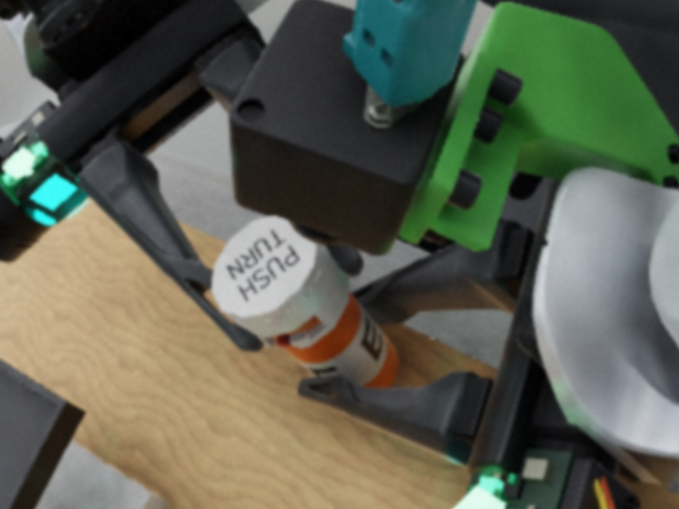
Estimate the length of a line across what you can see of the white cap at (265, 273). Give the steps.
Physical size ≈ 3.8 cm
Opposite edges: (226, 243), (335, 326)
Size in pixels = √((335 - 226)² + (326 - 243)²) = 137 px
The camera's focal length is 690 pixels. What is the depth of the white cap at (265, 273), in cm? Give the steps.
Distance = focal length × physical size / size in pixels = 690 × 3.8 / 137 = 19.1 cm
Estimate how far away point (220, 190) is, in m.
0.41
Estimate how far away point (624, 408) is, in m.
0.12
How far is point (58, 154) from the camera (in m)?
0.20
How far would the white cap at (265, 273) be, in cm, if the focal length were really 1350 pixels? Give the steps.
Distance = focal length × physical size / size in pixels = 1350 × 3.8 / 137 = 37.4 cm
